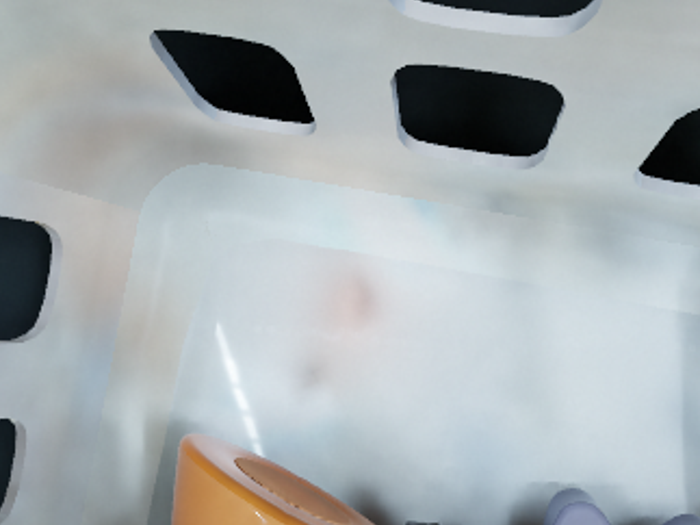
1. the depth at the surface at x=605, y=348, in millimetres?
About 124 millimetres from the camera.
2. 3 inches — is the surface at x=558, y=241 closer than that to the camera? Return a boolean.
false
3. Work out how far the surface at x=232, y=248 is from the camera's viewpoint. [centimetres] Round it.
About 13 centimetres.
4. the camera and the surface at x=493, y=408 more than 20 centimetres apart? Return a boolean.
false
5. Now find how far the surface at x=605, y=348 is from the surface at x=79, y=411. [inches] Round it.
It's about 3 inches.
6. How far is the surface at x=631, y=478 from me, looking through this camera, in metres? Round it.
Its depth is about 0.12 metres.
